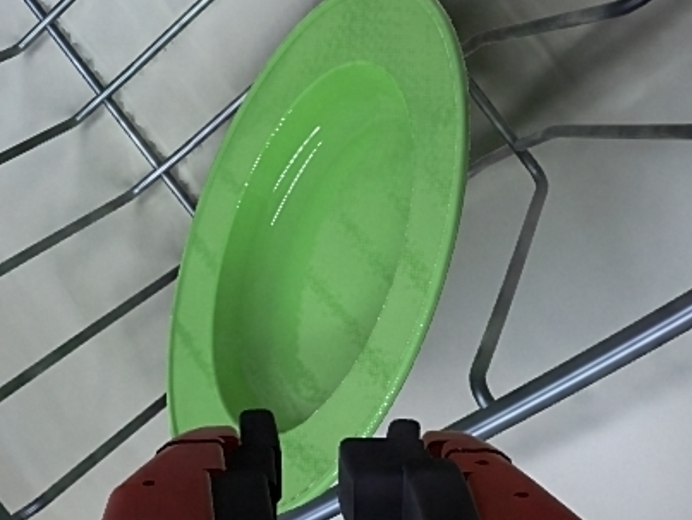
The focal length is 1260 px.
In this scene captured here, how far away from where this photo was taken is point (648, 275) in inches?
12.28

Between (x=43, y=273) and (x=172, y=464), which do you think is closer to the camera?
(x=172, y=464)

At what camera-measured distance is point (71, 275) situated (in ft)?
1.251

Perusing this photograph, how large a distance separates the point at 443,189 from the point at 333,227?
0.069 meters

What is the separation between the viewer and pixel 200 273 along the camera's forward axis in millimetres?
328

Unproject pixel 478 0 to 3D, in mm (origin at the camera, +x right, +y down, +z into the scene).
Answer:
(32, -62, 303)

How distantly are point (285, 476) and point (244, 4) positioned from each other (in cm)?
13.1

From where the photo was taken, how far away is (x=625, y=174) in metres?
0.305

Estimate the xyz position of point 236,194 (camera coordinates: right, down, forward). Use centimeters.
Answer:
(-2.8, -1.7, 32.4)

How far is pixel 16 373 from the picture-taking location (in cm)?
40.4

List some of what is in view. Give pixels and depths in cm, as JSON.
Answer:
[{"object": "green plate", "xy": [328, 344], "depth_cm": 28.8}]

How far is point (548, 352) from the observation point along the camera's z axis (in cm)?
33.0

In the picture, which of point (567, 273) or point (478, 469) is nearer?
point (478, 469)

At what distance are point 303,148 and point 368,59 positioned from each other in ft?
0.141

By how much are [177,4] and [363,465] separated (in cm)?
20.6

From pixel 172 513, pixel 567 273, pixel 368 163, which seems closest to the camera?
pixel 172 513

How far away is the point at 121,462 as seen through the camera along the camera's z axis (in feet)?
1.314

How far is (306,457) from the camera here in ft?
0.832
